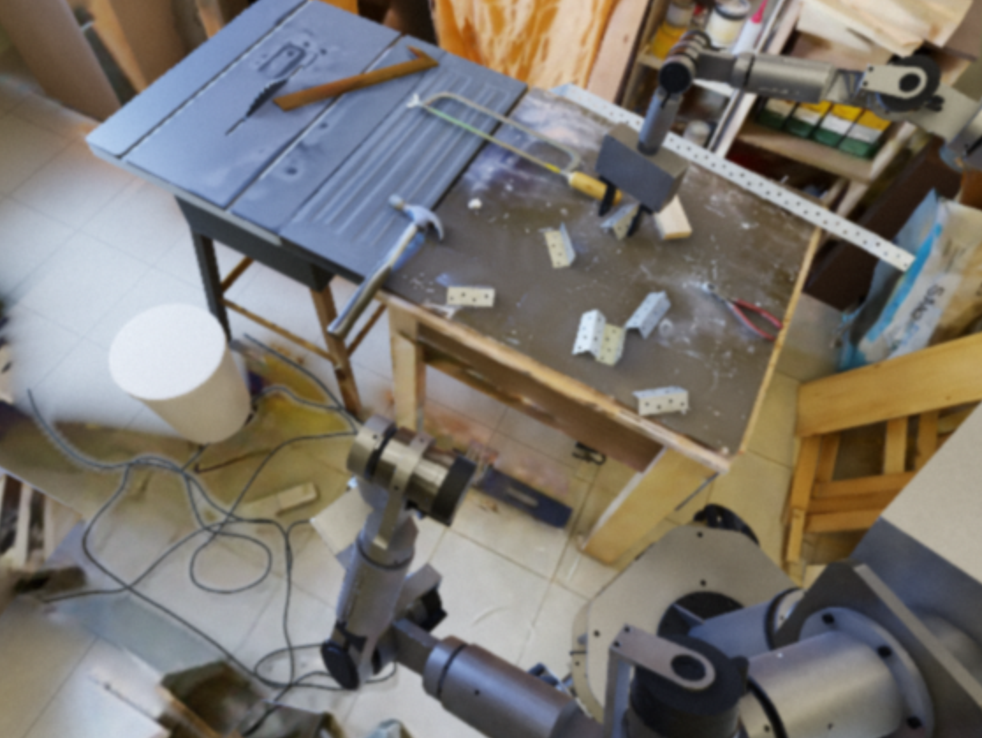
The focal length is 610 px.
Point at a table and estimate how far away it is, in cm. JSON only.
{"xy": [322, 194], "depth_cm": 116.8}
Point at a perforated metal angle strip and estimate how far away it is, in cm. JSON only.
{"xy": [842, 226], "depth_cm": 117.4}
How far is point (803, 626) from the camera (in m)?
0.573
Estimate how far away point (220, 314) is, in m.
1.832
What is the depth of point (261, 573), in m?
1.648
